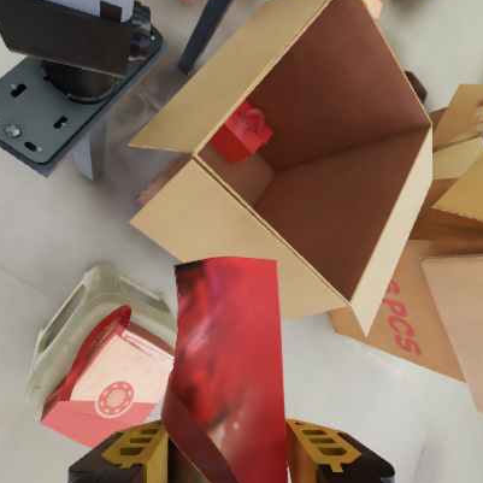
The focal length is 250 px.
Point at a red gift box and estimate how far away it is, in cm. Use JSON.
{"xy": [223, 375], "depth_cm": 12.6}
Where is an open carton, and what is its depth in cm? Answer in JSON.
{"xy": [376, 180], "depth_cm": 53.8}
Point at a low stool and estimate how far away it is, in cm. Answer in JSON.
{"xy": [82, 318], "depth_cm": 43.3}
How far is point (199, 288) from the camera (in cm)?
13.4
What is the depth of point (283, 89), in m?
0.67
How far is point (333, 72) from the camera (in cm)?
55.9
